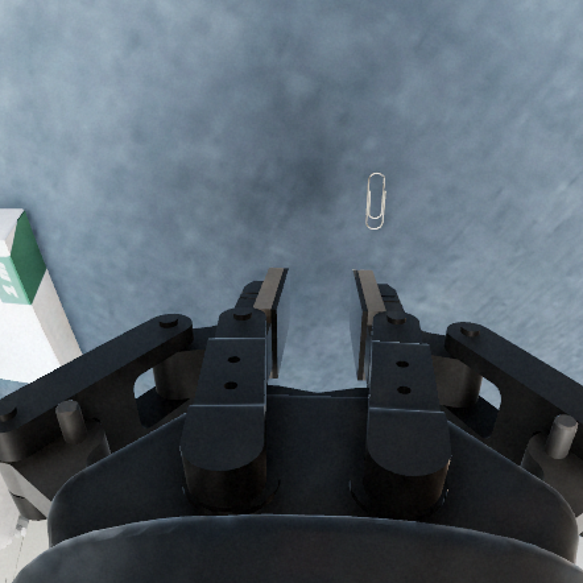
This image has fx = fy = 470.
which one is more distant the surface at x=49, y=223 or the surface at x=562, y=164
1) the surface at x=562, y=164 2) the surface at x=49, y=223
-> 2
Estimate the true distance between the surface at x=162, y=135 and the surface at x=562, y=164.
1) 99 millimeters 2) 61 millimeters 3) 162 millimeters 4) 37 millimeters
-> 3
Looking at this photo, what's the depth of the surface at x=96, y=410?
1) 49 millimeters 2) 90 millimeters 3) 168 millimeters
-> 2
